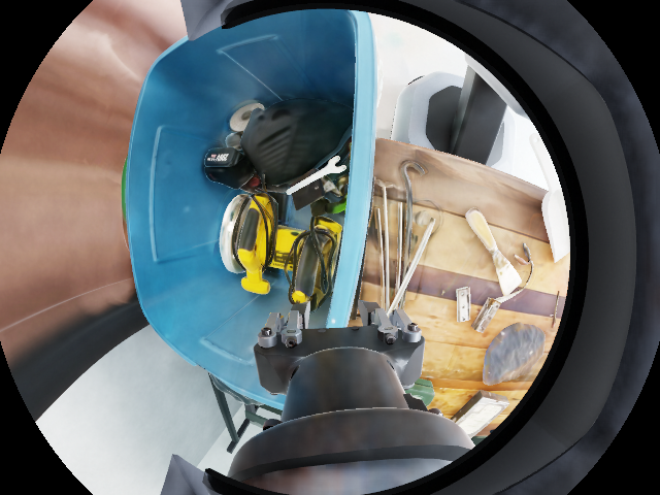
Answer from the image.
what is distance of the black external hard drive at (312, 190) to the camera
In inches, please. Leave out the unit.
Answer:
24.0
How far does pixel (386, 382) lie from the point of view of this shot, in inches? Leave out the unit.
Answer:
2.7
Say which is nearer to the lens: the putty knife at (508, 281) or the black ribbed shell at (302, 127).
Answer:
putty knife
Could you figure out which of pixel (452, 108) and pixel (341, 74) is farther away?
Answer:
pixel (452, 108)
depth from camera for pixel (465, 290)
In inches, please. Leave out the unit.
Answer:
13.6
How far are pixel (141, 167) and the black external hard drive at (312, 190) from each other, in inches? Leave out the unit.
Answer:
17.1
